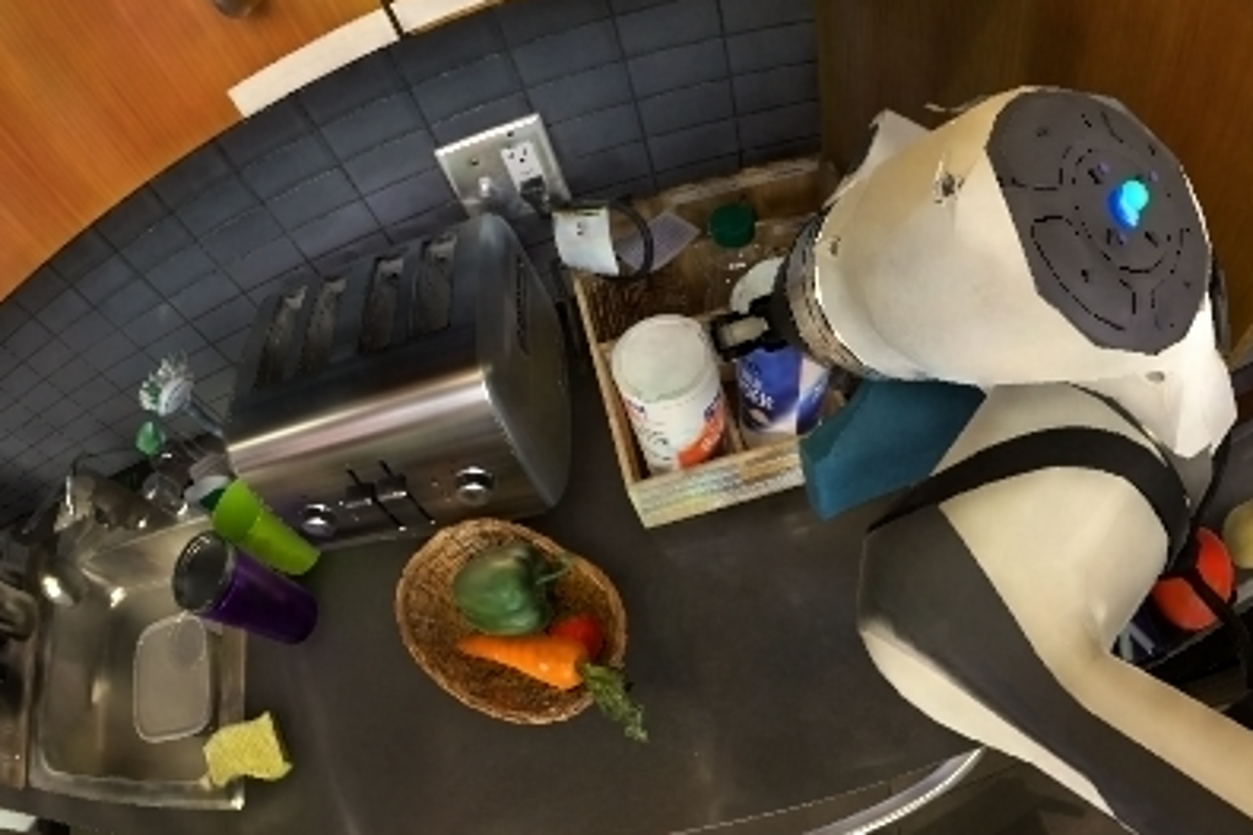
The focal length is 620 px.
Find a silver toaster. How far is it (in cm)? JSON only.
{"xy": [417, 357], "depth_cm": 48.4}
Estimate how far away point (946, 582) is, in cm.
16.1
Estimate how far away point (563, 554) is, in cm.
51.8
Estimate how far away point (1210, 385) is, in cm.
12.3
